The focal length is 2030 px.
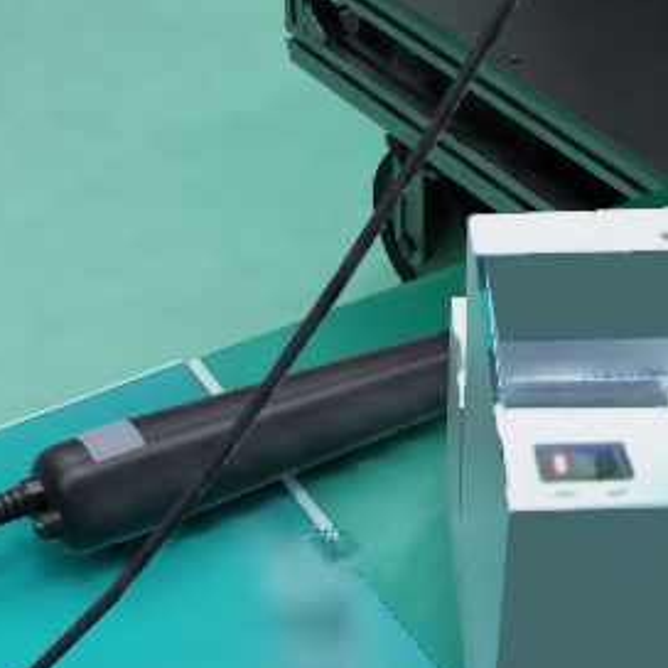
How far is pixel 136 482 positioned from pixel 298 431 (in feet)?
0.190

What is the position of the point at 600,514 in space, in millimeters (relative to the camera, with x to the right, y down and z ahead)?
(59, 40, 446)

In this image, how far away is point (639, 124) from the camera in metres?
1.468

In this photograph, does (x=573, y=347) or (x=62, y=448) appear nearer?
(x=573, y=347)

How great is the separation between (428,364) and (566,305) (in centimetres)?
15.9

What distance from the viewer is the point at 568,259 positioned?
0.525 metres

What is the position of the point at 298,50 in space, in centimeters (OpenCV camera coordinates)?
(-3.1, -24.8, 179.5)

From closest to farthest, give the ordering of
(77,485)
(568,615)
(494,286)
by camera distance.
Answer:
1. (568,615)
2. (494,286)
3. (77,485)

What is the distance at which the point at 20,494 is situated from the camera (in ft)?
2.105

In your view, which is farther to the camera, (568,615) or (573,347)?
(573,347)

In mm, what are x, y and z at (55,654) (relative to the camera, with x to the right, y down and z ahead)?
(-69, 80, 513)

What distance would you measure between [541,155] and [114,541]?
3.315 feet

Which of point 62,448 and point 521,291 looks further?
point 62,448

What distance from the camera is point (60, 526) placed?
0.635 m

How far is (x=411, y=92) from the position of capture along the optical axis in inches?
67.07

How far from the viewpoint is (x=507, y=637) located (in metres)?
0.470

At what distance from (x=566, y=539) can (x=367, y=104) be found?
1.302 metres

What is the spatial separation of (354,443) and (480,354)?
0.175 metres

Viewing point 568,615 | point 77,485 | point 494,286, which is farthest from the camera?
point 77,485

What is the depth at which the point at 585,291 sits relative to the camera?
0.531 metres

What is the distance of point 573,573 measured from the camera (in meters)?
0.457

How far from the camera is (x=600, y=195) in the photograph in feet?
5.303

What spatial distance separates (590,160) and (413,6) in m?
0.222
